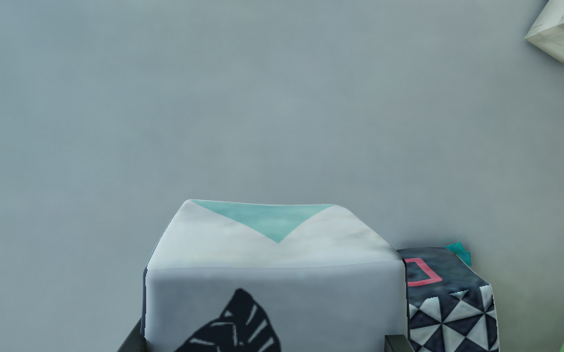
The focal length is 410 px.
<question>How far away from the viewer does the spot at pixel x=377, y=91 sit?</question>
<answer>304 mm</answer>
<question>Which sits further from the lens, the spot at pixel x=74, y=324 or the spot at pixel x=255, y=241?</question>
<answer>the spot at pixel x=74, y=324</answer>
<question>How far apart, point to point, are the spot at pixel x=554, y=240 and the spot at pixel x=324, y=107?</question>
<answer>204 mm</answer>
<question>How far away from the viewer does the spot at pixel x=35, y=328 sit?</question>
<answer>335 mm</answer>
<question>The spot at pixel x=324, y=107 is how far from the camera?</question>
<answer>307 mm</answer>
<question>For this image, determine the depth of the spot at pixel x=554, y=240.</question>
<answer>313 mm</answer>
